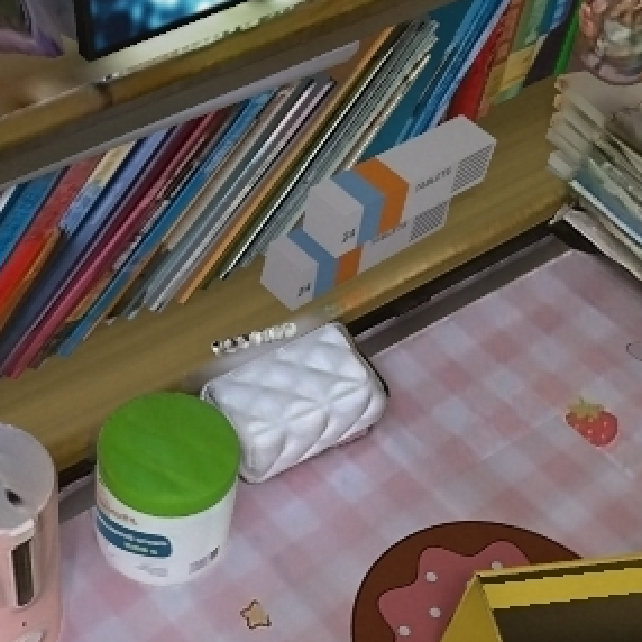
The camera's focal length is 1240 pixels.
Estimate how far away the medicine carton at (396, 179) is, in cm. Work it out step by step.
Real size: about 5.2 cm
Opposite edges: (382, 152), (415, 215)
Apparent size = sqrt((415 - 382)^2 + (215 - 152)^2) = 71 px
Depth = focal length * real size / apparent size = 1240 * 5.2 / 71 = 90.8 cm
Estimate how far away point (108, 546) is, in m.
0.790
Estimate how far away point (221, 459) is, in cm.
74.5
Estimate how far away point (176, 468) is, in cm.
73.9
